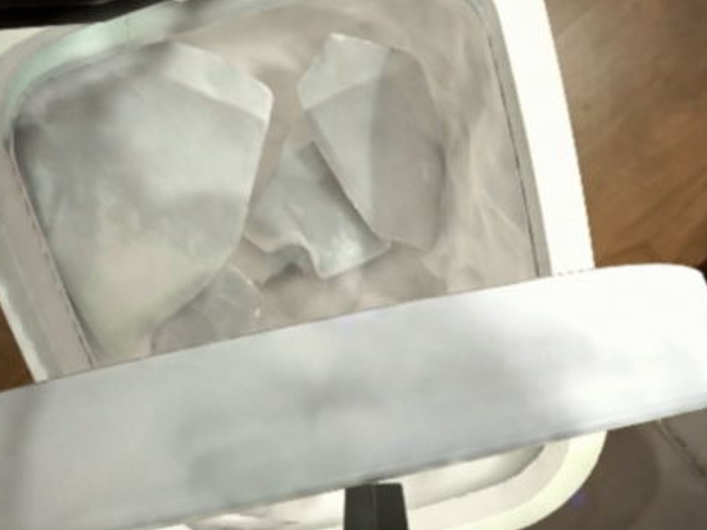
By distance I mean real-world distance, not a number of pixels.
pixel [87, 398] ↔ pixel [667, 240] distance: 95.3 cm
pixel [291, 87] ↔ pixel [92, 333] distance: 27.8 cm
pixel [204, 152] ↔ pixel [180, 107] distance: 3.7 cm
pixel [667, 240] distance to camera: 90.2 cm
